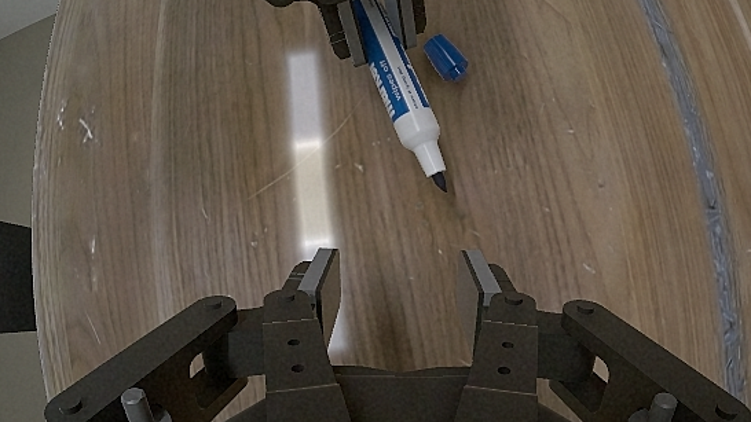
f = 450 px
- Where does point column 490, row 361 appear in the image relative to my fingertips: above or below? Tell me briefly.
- Point column 490, row 361 appears below the fingertips in the image.
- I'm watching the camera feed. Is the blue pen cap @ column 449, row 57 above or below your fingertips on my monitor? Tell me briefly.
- In the camera image, the blue pen cap @ column 449, row 57 is above the fingertips.
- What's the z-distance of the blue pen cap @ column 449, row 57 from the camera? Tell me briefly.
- I'd say 25 cm.
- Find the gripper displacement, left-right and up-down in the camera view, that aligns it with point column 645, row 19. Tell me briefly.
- Shift 18 cm to the right and 12 cm up.
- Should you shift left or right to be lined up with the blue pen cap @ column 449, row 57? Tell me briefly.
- For the blue pen cap @ column 449, row 57, it's right.
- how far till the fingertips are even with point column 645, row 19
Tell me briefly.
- Close to 16 cm.
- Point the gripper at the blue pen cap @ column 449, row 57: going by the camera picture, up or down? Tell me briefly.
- Direction: up.
